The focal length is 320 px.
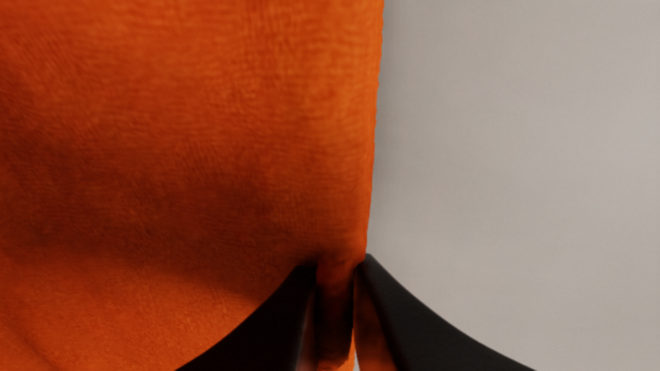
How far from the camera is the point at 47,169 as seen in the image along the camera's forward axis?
0.080m

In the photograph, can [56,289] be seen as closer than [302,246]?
No

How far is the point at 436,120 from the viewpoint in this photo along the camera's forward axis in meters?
0.091

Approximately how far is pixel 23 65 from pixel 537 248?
0.142 m

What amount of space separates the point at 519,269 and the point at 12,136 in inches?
5.90

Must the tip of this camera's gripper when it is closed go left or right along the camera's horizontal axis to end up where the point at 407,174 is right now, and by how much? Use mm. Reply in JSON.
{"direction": "right", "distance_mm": 22}

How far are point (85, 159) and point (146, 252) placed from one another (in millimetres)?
31

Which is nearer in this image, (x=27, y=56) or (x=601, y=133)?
(x=27, y=56)

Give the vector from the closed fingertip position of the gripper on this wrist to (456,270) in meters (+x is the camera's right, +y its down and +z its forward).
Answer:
(0.044, 0.000, 0.024)

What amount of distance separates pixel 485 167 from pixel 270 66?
0.071 metres

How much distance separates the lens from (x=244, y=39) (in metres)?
0.054

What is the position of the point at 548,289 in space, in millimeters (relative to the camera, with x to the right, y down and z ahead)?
(78, 37, 116)

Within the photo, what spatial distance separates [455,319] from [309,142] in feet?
0.359

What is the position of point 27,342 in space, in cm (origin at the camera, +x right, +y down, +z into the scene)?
(-12.0, 6.2, 12.8)

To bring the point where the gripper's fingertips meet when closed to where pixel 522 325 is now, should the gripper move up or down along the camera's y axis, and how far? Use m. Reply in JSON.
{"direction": "down", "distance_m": 0.024}

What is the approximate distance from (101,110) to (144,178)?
17mm

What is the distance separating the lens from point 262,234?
0.078 m

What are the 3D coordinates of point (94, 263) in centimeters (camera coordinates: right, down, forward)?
(-7.0, 2.3, 9.6)

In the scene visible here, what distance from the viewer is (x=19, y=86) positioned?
64mm

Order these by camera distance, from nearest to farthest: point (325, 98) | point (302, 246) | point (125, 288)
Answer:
point (325, 98)
point (302, 246)
point (125, 288)

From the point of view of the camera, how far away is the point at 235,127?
0.064 m

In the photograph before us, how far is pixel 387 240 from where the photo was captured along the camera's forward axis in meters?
0.116

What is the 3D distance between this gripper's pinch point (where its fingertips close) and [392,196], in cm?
3.5

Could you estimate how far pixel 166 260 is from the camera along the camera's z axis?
0.094 meters

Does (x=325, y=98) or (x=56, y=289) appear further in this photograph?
(x=56, y=289)

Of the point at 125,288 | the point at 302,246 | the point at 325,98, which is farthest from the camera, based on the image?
the point at 125,288

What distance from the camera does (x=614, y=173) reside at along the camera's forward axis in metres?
0.090
